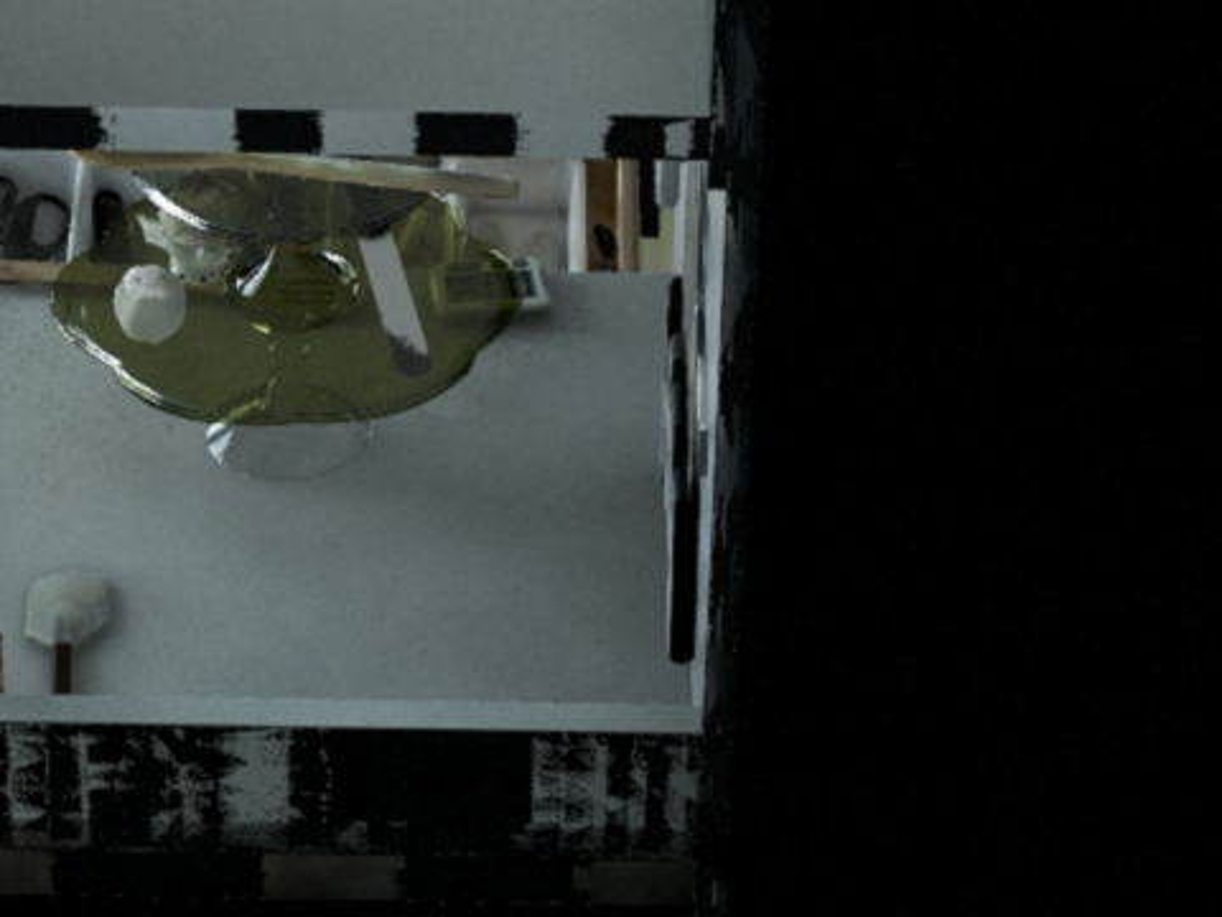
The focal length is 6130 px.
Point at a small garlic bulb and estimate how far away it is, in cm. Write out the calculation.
Position in the image: (146, 317)
Edges: (150, 264), (150, 340)
Span in the image = 340 - 264 = 76 px
True span ≈ 5.0 cm
Depth = focal length × true span / span in the image = 6130 × 5.0 / 76 = 403.3 cm
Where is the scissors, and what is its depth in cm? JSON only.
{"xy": [8, 243], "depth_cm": 461.7}
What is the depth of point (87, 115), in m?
3.507
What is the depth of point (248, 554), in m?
4.076
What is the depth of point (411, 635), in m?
4.006
